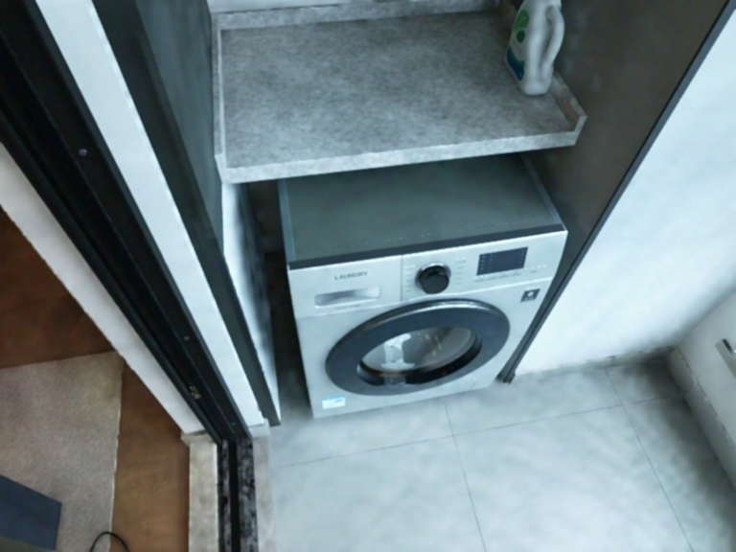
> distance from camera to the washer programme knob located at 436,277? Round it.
~106 centimetres
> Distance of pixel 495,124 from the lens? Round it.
~112 centimetres
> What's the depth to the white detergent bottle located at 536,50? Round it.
~112 centimetres
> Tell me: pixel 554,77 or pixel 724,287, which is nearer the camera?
pixel 554,77
